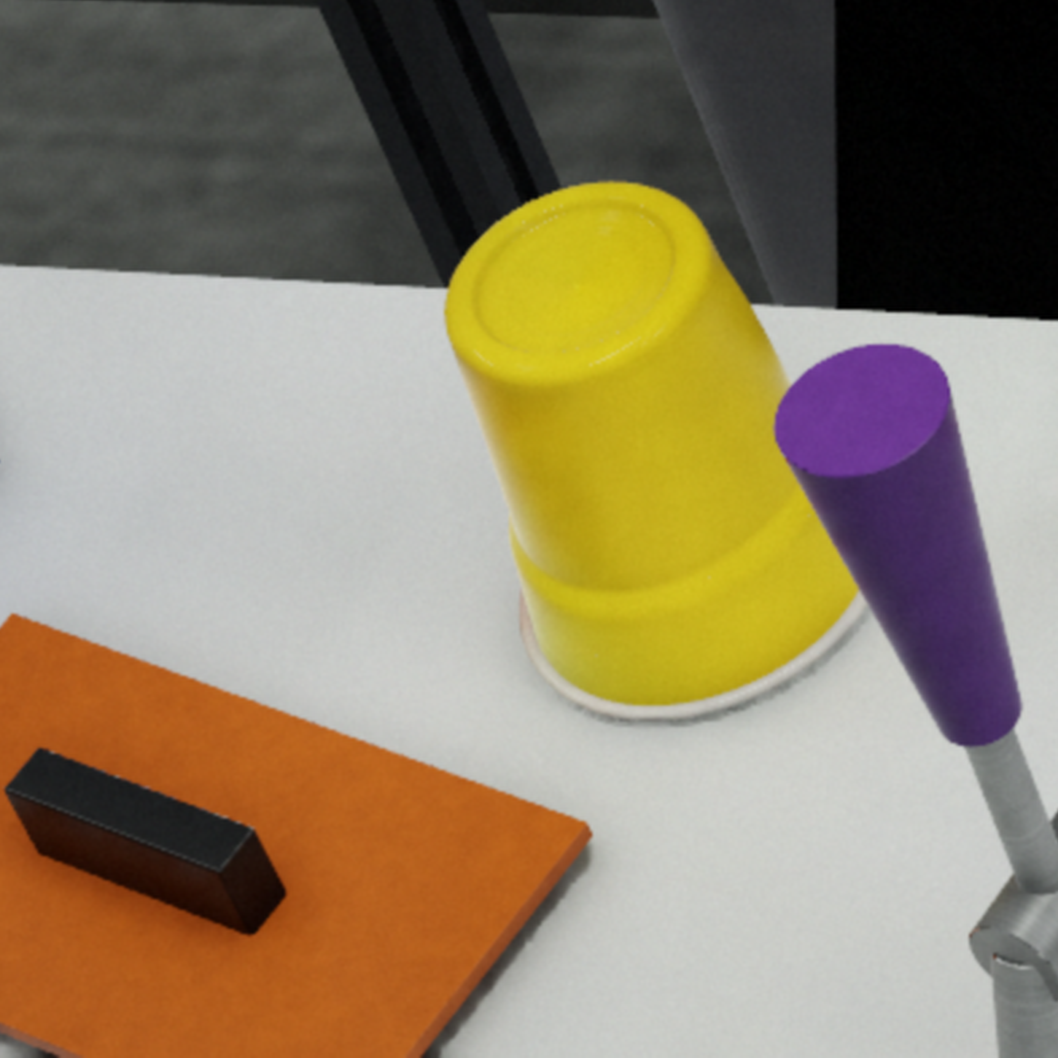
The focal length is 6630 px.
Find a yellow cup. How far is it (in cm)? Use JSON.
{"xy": [652, 494], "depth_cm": 122.2}
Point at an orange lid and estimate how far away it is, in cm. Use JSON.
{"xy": [20, 870], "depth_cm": 126.6}
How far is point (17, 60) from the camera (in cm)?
266.0
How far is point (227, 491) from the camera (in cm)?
133.5
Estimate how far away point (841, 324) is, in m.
1.32
